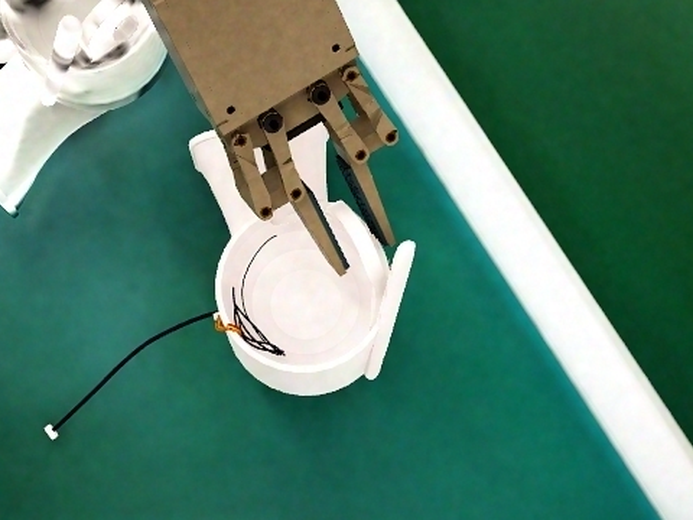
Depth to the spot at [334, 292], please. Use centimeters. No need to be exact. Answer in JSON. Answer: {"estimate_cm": 107}
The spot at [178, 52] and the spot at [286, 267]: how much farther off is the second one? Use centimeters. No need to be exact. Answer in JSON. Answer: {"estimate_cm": 19}
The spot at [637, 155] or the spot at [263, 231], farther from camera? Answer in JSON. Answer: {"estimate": "spot at [637, 155]"}
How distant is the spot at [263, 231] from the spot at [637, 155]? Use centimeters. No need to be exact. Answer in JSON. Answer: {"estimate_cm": 30}
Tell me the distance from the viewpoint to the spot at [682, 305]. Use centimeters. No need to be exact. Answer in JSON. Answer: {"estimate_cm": 118}
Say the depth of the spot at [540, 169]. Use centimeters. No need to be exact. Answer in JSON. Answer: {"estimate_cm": 120}
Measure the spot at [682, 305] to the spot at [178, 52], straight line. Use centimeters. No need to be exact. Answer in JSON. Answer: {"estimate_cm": 45}
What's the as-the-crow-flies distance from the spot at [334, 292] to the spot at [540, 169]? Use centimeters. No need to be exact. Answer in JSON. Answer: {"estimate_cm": 21}
